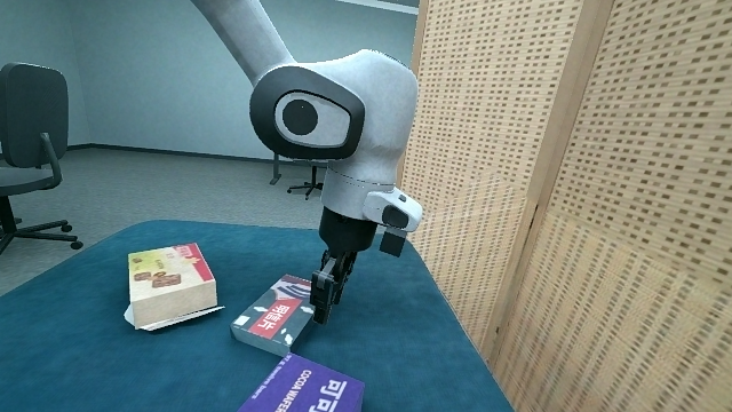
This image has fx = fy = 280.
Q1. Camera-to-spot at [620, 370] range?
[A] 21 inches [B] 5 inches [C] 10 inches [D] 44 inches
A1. [A]

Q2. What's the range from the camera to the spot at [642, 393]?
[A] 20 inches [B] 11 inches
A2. [A]

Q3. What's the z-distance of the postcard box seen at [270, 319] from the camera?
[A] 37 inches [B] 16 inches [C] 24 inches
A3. [B]

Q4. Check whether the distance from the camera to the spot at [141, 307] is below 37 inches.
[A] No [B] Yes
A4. [B]

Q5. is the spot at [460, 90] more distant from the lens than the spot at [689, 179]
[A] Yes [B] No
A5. [A]

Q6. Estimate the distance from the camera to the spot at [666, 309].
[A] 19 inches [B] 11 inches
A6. [A]

